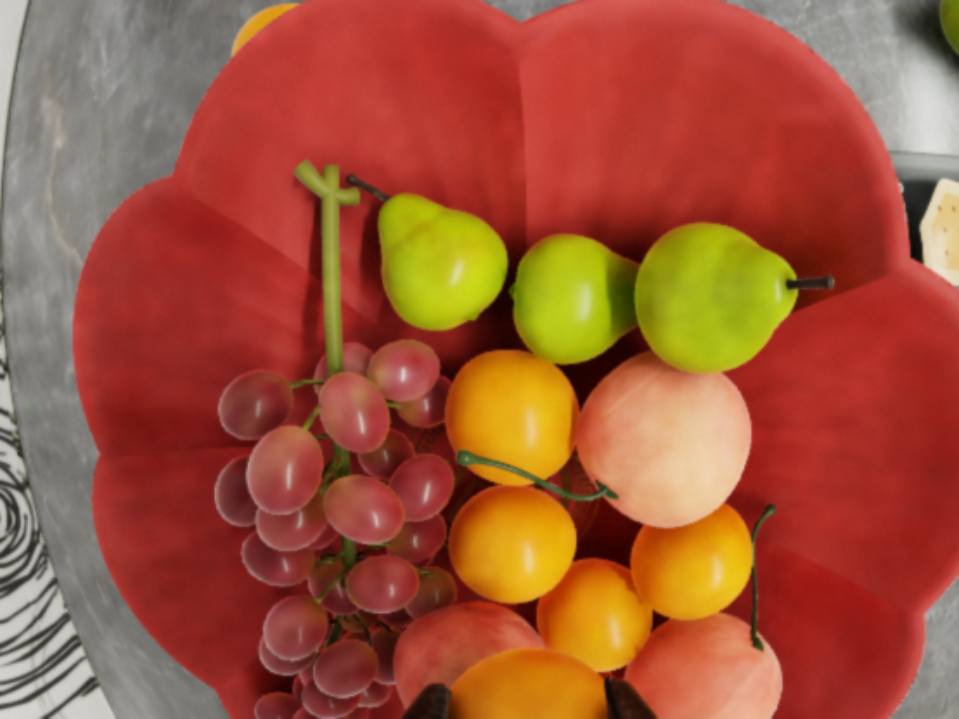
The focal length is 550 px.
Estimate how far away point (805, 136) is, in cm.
9.4
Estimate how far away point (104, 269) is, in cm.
11.9
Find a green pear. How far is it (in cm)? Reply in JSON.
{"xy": [686, 321], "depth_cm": 10.0}
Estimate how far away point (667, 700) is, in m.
0.106
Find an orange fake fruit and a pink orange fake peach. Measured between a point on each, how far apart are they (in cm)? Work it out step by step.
Orange fake fruit: pixel (528, 553), depth ≈ 12.2 cm
Pink orange fake peach: pixel (674, 427), depth ≈ 10.6 cm
Offset in the image plane ≈ 4.6 cm
Depth offset = 12.2 - 10.6 = 1.6 cm
Straight-line distance = sqrt(offset in the image plane^2 + depth offset^2) = sqrt(4.6^2 + 1.6^2) = 4.9 cm
